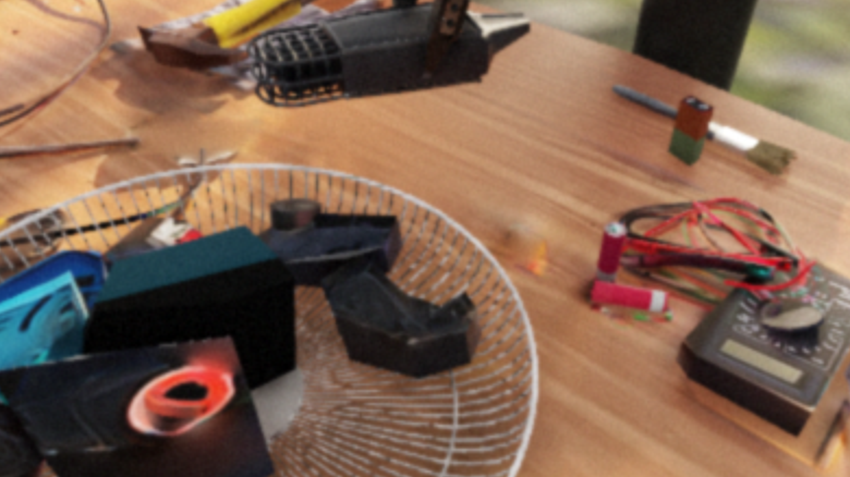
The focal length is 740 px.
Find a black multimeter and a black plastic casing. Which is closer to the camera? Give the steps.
Black multimeter: pixel (763, 375), depth ≈ 42.7 cm
Black plastic casing: pixel (356, 40), depth ≈ 50.5 cm
Compare the depths: 42.7 < 50.5
Closer: black multimeter
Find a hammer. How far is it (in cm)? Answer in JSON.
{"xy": [201, 44], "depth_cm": 67.0}
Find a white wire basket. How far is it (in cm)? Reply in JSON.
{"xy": [271, 395], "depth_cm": 42.5}
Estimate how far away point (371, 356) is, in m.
0.433
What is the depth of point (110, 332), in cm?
36.9
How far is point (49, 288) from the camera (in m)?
0.374
